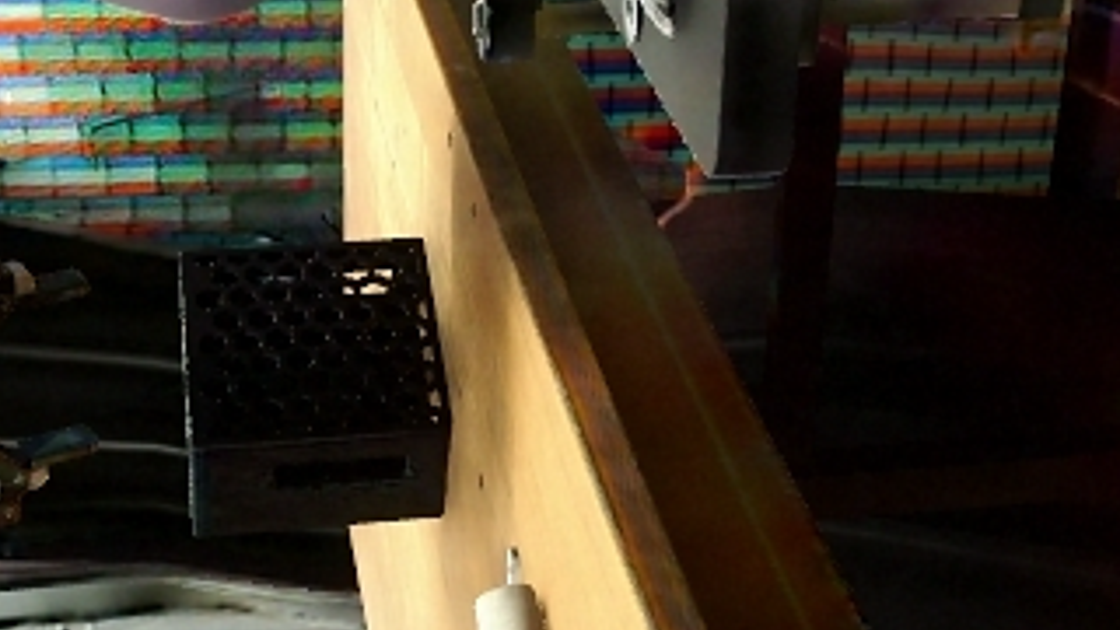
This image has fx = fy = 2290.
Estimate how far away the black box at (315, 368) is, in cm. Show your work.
Real size ≈ 15.6 cm
Opposite edges: (308, 241), (324, 528)
Apparent size = √((324 - 308)² + (528 - 241)²) = 287 px
Depth = focal length × real size / apparent size = 2290 × 15.6 / 287 = 124.5 cm
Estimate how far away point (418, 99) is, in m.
1.282
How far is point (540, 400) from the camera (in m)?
0.924
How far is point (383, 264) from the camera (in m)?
1.280
